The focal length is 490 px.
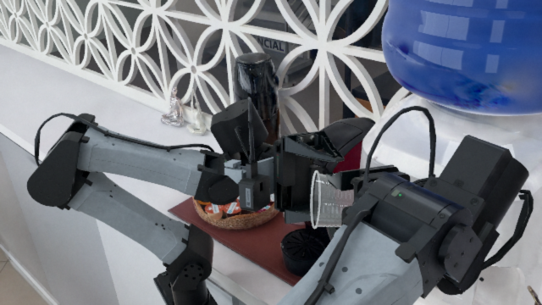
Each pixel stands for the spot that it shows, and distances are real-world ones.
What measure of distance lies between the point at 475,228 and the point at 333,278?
0.149 m

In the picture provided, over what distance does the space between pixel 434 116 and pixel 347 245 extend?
1.305 ft

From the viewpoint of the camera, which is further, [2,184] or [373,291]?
[2,184]

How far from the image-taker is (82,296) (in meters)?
1.882

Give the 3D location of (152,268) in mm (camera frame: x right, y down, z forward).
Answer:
(-306, 302, 1267)

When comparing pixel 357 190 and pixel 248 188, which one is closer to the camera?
pixel 357 190

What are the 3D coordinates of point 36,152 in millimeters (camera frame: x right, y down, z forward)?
(-386, -1, 807)

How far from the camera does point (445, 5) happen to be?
55.0cm

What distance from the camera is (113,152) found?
72.1 centimetres

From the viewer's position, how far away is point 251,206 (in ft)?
2.070

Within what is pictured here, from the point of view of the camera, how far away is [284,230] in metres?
1.107

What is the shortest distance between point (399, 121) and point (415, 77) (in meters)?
0.119

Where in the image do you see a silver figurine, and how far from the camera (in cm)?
[179,118], 163.0 cm

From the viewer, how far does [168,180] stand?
74.8 cm

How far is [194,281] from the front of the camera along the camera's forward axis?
831 mm

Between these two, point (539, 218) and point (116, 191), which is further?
point (116, 191)

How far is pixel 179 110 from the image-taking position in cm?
163.7

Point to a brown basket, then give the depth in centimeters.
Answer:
(251, 218), 110.2 centimeters

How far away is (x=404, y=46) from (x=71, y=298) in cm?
187.4

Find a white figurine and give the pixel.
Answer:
(201, 130)
